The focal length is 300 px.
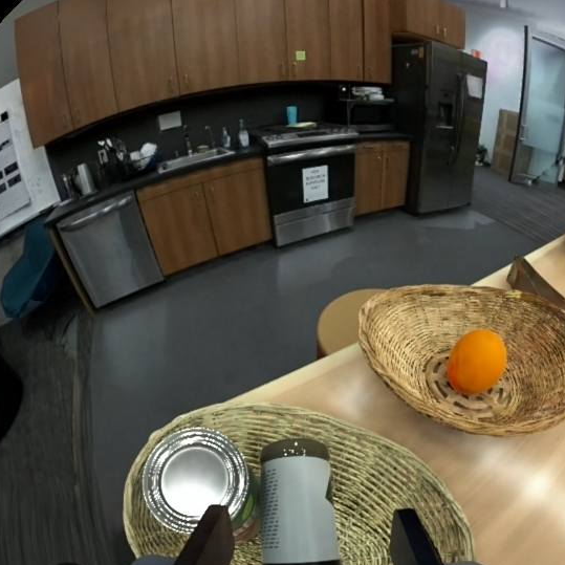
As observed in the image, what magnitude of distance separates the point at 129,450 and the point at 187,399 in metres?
0.41

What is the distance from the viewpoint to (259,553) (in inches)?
5.92

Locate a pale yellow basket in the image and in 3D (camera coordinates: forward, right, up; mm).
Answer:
(388, 447), at (167, 68, -107)

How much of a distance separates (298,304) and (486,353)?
172.0cm

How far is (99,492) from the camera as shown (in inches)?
39.39

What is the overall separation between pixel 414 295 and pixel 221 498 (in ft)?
0.82

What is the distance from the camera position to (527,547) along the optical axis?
0.346ft

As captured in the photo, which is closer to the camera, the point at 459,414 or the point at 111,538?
the point at 459,414

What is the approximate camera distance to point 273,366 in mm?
1538

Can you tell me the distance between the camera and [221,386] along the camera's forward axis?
4.811ft

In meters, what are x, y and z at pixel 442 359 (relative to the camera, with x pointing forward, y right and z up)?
(0.271, 0.164, -0.077)

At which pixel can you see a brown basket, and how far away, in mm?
(383, 360), 234 mm

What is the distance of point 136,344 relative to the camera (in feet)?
5.88

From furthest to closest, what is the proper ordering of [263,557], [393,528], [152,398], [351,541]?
1. [152,398]
2. [351,541]
3. [263,557]
4. [393,528]

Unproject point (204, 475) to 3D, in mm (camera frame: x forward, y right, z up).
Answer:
(141, -47, -106)

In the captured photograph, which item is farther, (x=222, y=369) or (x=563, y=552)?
(x=222, y=369)

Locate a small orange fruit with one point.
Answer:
(483, 352)

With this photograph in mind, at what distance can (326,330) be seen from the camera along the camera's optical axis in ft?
2.44

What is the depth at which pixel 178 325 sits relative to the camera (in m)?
1.89

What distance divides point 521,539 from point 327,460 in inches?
7.12
